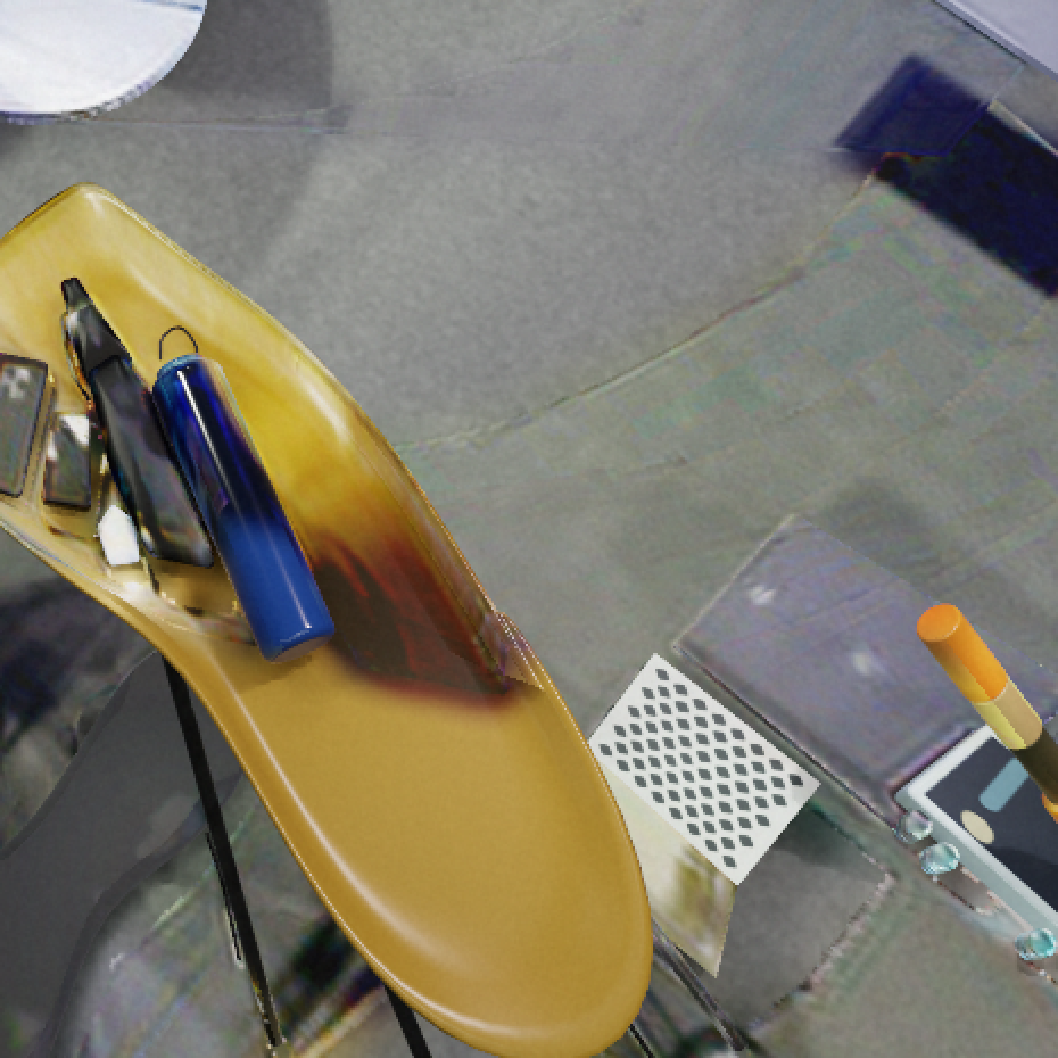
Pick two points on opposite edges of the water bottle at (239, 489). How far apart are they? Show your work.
Physical size ≈ 8.8 cm
Endpoints: (200, 507), (270, 477)
Size in pixels = √((270 − 200)² + (507 − 477)²) = 76 px
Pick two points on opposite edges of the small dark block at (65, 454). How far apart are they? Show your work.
Physical size ≈ 12.1 cm
Endpoints: (65, 411), (65, 509)
Size in pixels = 509 − 411 = 98 px
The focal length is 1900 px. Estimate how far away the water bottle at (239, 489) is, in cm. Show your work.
Depth = focal length × physical size ÷ size in pixels = 1900 × 8.8 ÷ 76 = 220.0 cm
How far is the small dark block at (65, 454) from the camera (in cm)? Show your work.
Depth = focal length × physical size ÷ size in pixels = 1900 × 12.1 ÷ 98 = 234.6 cm
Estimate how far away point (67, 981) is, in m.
2.731
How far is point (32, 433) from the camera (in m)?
2.275
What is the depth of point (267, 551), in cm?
215.3
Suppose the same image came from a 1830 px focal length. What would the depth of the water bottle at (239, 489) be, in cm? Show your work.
Depth = focal length × physical size ÷ size in pixels = 1830 × 8.8 ÷ 76 = 211.9 cm
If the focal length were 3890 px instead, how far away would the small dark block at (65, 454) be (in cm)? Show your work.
Depth = focal length × physical size ÷ size in pixels = 3890 × 12.1 ÷ 98 = 480.3 cm
